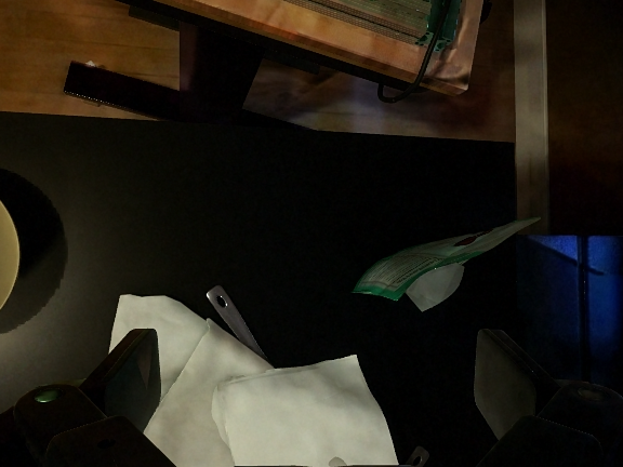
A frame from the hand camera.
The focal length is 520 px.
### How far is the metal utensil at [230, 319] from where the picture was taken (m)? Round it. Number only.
0.56

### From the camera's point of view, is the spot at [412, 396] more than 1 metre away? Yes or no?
no

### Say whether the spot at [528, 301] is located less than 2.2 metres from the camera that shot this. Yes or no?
yes

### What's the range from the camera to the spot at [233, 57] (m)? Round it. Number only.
0.81

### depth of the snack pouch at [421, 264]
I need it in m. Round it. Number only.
0.48

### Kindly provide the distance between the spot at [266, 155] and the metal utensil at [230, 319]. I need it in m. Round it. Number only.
0.18

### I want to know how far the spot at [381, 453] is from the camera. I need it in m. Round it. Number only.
0.54

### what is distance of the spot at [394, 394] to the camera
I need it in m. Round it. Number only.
0.60

